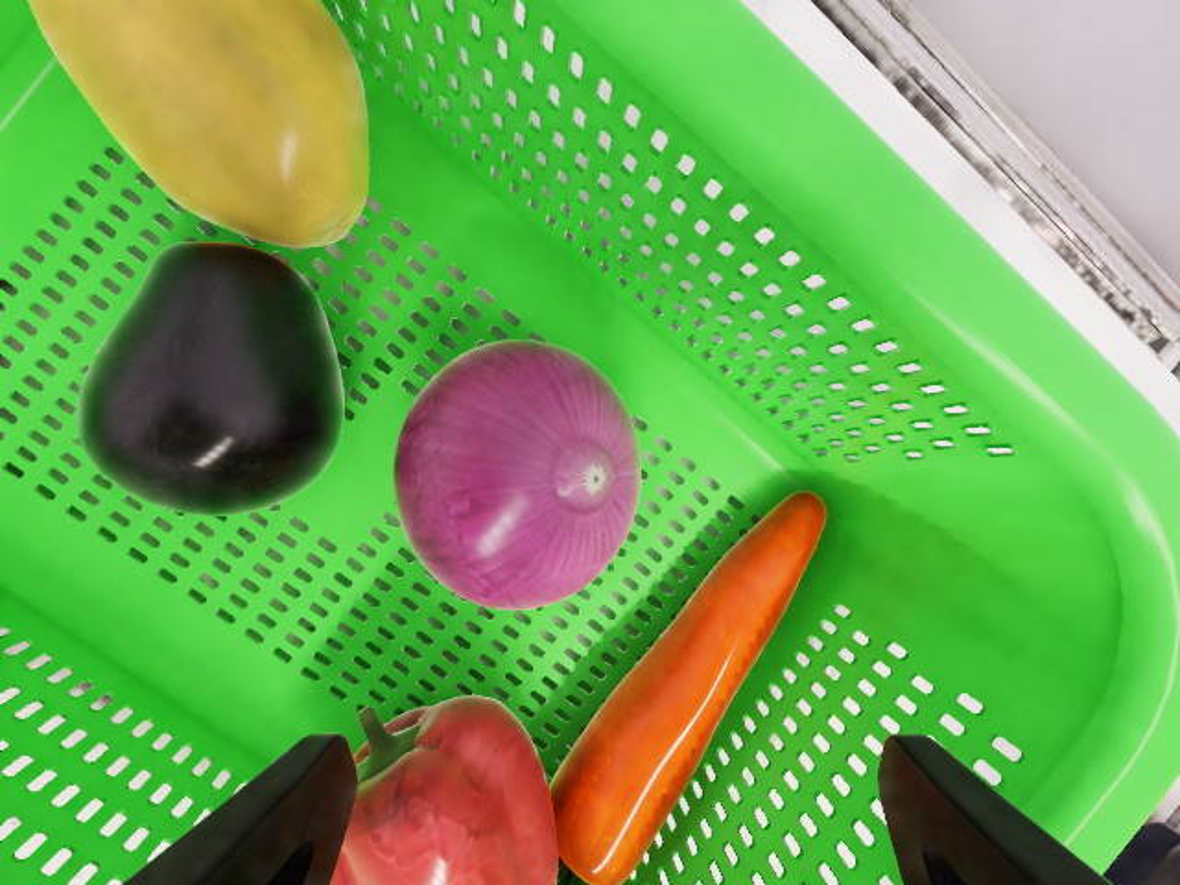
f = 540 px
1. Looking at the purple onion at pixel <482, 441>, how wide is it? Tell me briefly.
My estimate is 67 mm.
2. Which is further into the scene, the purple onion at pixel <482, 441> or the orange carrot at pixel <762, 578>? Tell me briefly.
The orange carrot is farther.
